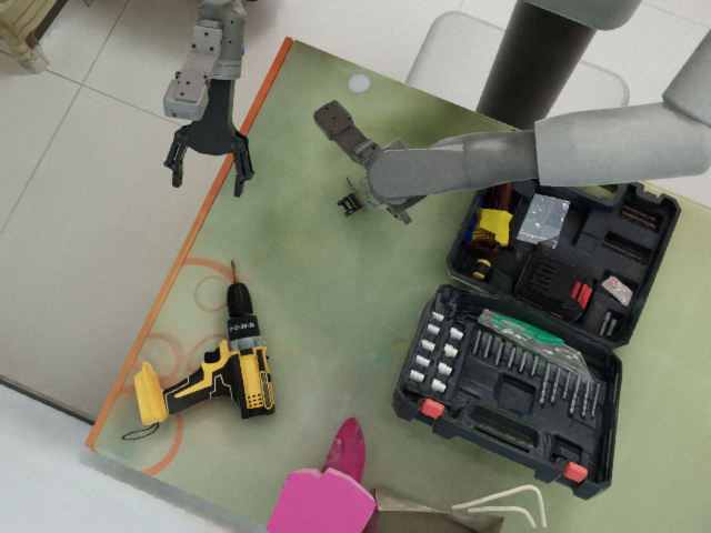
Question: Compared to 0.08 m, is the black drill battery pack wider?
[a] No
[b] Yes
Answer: [b] Yes

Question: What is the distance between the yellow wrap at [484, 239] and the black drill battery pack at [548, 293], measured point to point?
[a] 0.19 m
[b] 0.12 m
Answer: [b] 0.12 m

